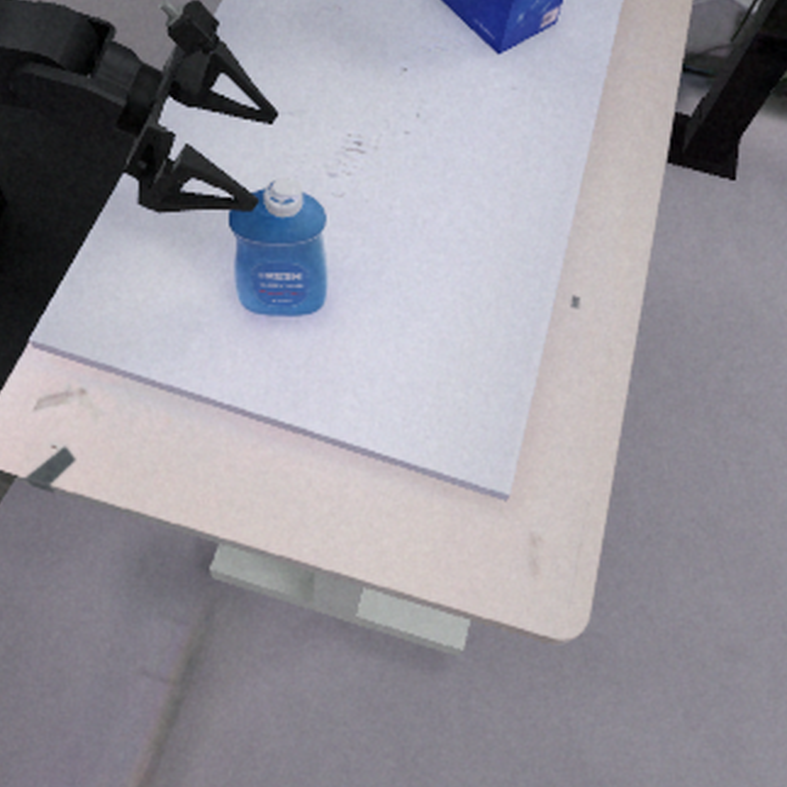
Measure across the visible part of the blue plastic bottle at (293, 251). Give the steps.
Physical size ≈ 8.6 cm
Edge pixels: (234, 254), (326, 250)
Apparent size = √((326 - 234)² + (254 - 250)²) = 92 px
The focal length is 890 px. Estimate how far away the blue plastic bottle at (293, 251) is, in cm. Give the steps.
Distance = focal length × physical size / apparent size = 890 × 8.6 / 92 = 83.2 cm
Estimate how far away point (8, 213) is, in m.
1.45
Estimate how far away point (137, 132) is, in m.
0.69
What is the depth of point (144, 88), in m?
0.67
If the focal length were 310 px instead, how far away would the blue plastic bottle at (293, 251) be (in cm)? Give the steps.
Distance = focal length × physical size / apparent size = 310 × 8.6 / 92 = 29.0 cm
